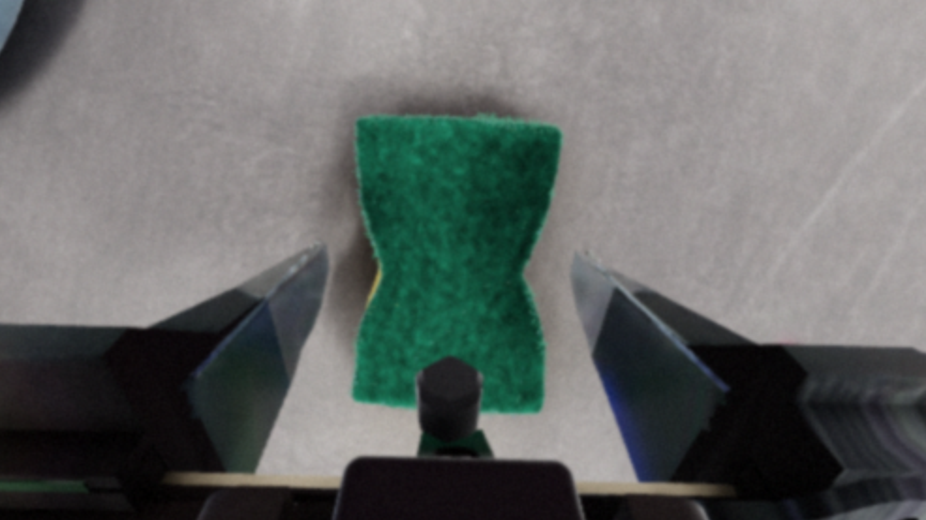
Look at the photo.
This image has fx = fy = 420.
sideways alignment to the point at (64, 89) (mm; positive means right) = -145
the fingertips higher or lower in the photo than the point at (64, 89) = lower
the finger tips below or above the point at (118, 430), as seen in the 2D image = above
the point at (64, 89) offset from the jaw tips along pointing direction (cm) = 5
